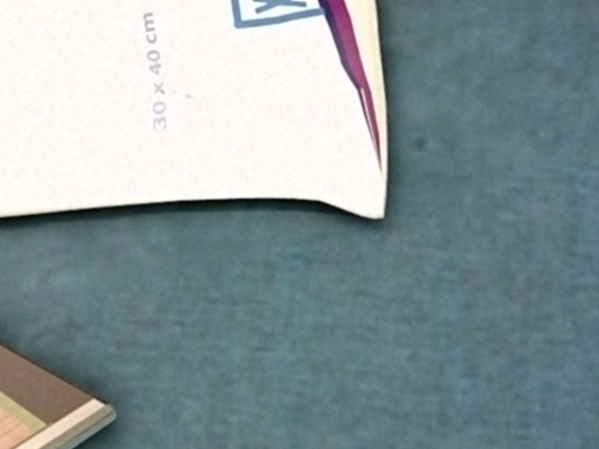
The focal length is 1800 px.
Question: What's the z-distance of pixel 167,392 from the camera?
A: 685 millimeters
B: 286 millimeters
C: 1060 millimeters
D: 443 millimeters
Answer: A: 685 millimeters

Question: Can you tell how far pixel 495,148 is from the camera?
A: 715 millimeters
B: 232 millimeters
C: 407 millimeters
Answer: A: 715 millimeters

Question: Is the separation between pixel 547,72 and the camera under 300 millimeters?
A: No
B: Yes
Answer: A: No

Question: Estimate the camera's range to pixel 331,293.
A: 698 millimeters
B: 1035 millimeters
C: 1533 millimeters
Answer: A: 698 millimeters

Question: Distance of pixel 547,72 relative to pixel 331,293?
A: 125 millimeters
B: 246 millimeters
Answer: A: 125 millimeters

